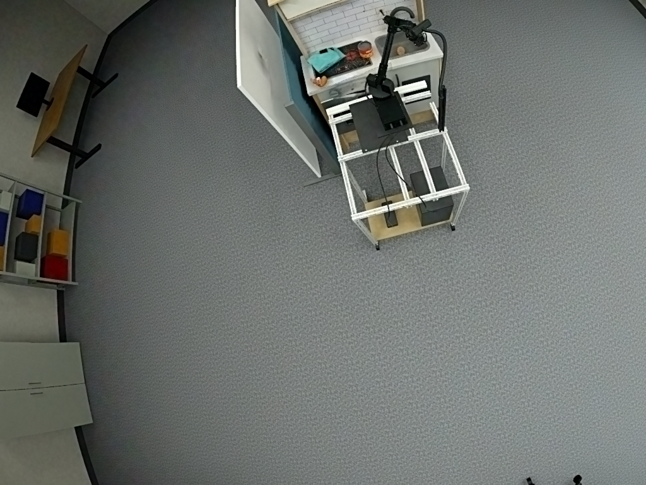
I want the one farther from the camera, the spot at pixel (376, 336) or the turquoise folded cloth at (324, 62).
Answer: the spot at pixel (376, 336)
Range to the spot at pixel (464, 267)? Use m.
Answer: approx. 1.56 metres
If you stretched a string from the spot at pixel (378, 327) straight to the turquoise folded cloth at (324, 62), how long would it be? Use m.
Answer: approx. 1.41 metres
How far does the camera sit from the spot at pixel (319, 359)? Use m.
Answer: approx. 1.71 metres
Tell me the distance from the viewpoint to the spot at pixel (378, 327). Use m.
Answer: approx. 1.65 metres
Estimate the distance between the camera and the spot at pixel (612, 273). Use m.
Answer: approx. 1.24 metres
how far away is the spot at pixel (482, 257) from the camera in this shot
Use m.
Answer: approx. 1.53 metres
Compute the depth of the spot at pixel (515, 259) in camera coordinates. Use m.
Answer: approx. 1.47 metres
